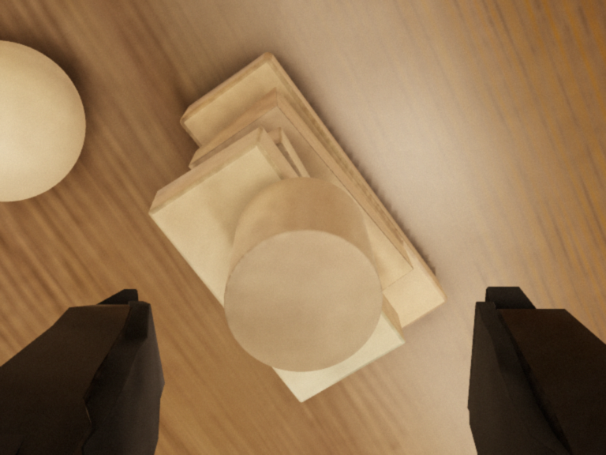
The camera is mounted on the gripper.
Should the TCP slide left or right to align with the wooden block seen at (202, 196)?
Answer: left
I want to know the distance between the gripper fingertips and the wooden cylinder seen at (327, 313).
Answer: about 0.6 in
Side offset from my fingertips to the point at (51, 50)?
Answer: 2.9 in to the left
How far is the point at (314, 236) displaced vertically from the end effector's aim, in the end effector frame?
Answer: 0.5 in up
Left of the end effector or right of it, where's the point at (192, 388)?
Answer: left
Distance from the jaw tips to the point at (192, 388) along the approach axis?
Answer: about 4.0 in
